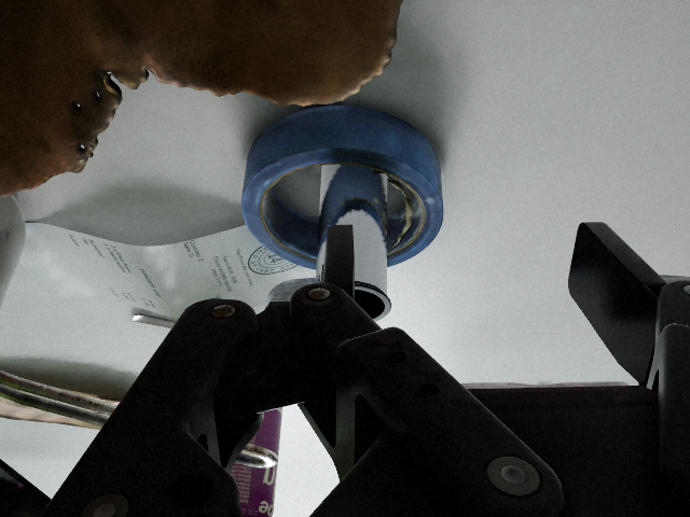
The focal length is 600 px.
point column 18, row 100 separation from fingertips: 6 in
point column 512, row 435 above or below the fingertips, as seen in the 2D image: below
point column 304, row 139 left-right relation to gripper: left
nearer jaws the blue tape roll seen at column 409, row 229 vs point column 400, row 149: point column 400, row 149
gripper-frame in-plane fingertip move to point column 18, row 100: left by 6 in, then up by 1 in
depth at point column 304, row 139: 10 in
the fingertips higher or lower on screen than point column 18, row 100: lower
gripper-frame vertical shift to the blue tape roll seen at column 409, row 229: down by 2 in
